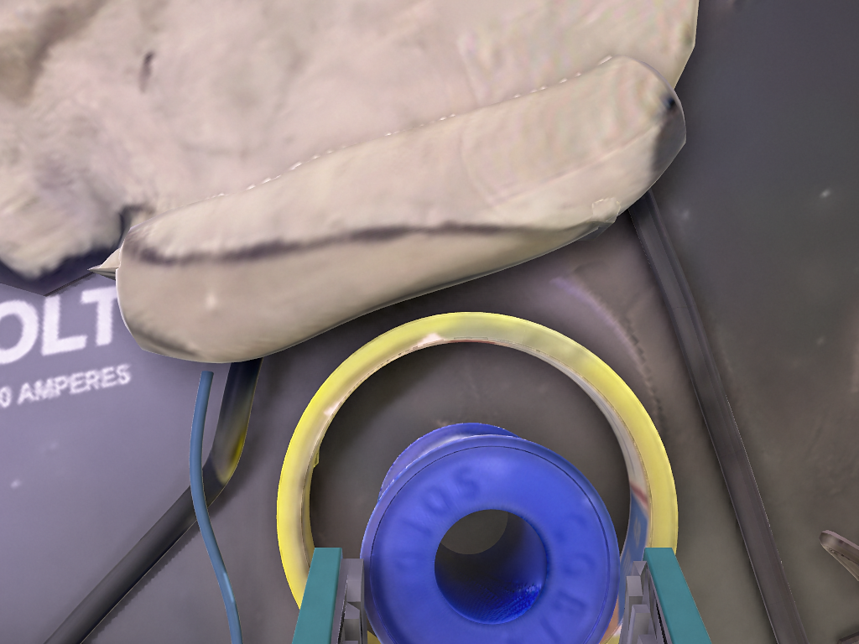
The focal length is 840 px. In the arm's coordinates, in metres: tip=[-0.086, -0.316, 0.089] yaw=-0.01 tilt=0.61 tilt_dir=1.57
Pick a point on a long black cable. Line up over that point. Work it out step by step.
Long black cable: pixel (758, 521)
Going straight down, the gripper lands at: (472, 529)
Gap right in the picture: about 0.067 m
Gap up in the picture: about 0.003 m
Picture right, in the arm's axes = (cos(yaw), sin(yaw)) = (cos(-0.01), sin(-0.01)) = (1.000, -0.010)
Picture up, in the arm's axes = (-sin(yaw), cos(yaw)) = (0.010, 1.000)
Move = gap right * picture right + gap up * picture up = 0.067 * (1.000, -0.010) + 0.003 * (0.010, 1.000) = (0.067, 0.002) m
New position = tip + move = (-0.086, -0.316) + (0.067, 0.002) = (-0.019, -0.314) m
Length of the move = sqrt(0.067^2 + 0.002^2) = 0.067 m
Lined up to begin with (within 0.02 m)? 0.067 >= 0.02, so no
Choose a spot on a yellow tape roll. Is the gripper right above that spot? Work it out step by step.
Yellow tape roll: pixel (656, 516)
Going straight down, the gripper lands at: (472, 529)
Gap right in the picture: about 0.039 m
Gap up in the picture: about 0.006 m
Picture right, in the arm's axes = (cos(yaw), sin(yaw)) = (cos(-0.01), sin(-0.01)) = (1.000, -0.010)
Picture up, in the arm's axes = (-sin(yaw), cos(yaw)) = (0.010, 1.000)
Move = gap right * picture right + gap up * picture up = 0.039 * (1.000, -0.010) + 0.006 * (0.010, 1.000) = (0.039, 0.006) m
New position = tip + move = (-0.086, -0.316) + (0.039, 0.006) = (-0.047, -0.310) m
Length of the move = sqrt(0.039^2 + 0.006^2) = 0.039 m
Lined up (within 0.02 m)? 0.039 >= 0.02, so no
